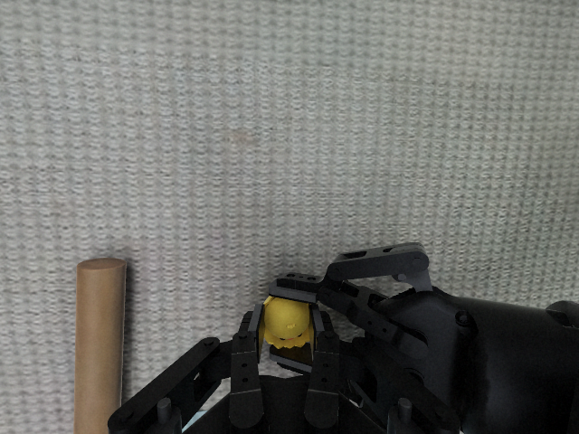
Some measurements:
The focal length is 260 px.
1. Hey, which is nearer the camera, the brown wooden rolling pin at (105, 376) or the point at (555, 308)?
The point at (555, 308), by the look of it.
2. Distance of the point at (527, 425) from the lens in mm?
It's roughly 114 millimeters from the lens.
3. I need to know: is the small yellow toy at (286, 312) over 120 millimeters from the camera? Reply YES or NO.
YES
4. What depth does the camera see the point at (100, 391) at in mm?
That's 179 millimeters.
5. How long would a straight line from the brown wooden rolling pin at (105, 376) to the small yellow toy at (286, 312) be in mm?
Roughly 133 millimeters in a straight line.
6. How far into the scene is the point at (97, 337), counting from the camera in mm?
It's roughly 172 millimeters from the lens.
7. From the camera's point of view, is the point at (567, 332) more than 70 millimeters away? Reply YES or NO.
YES
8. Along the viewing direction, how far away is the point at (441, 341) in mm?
Around 148 millimeters.
